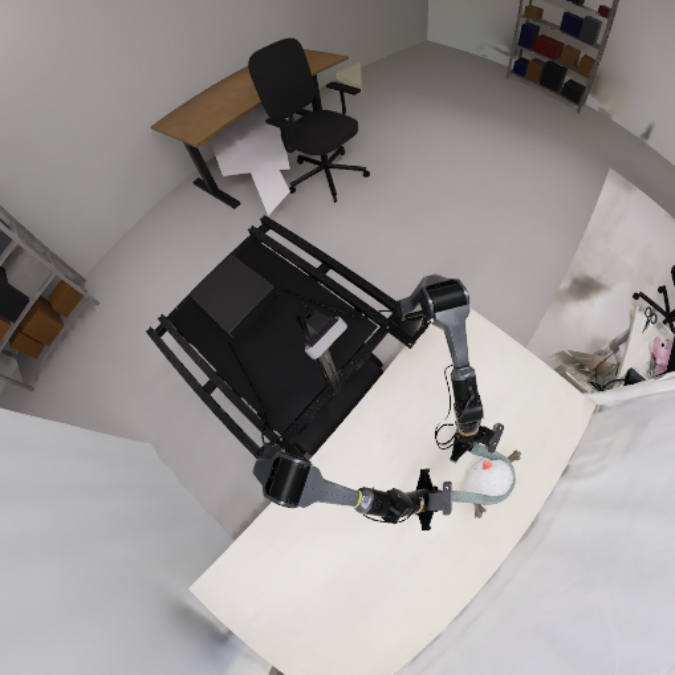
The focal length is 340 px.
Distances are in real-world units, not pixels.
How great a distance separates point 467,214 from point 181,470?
2.55m

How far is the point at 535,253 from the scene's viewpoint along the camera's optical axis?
206.9 centimetres

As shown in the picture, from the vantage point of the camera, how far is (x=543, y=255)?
6.758 ft

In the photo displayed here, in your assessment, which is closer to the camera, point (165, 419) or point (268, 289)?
point (268, 289)

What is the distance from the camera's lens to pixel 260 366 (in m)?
1.15

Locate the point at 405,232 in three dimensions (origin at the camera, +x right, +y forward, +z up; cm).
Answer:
(46.2, 221.9, 71.4)

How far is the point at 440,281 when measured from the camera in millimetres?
708

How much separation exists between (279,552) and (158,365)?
5.173 ft

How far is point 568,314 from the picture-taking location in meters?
1.87

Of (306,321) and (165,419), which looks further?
(165,419)

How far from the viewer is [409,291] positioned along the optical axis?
2.04 meters

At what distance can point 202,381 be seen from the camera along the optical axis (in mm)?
1954

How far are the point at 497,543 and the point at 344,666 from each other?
646mm

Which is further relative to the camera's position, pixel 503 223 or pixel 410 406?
pixel 503 223

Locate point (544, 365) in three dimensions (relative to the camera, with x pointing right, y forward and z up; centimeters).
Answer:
(73.3, 105.2, -9.4)

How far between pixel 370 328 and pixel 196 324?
26.11 inches

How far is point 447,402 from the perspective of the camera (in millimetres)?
1046

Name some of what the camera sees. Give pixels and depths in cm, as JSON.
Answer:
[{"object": "plush snowman", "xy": [496, 484], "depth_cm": 75.6}]
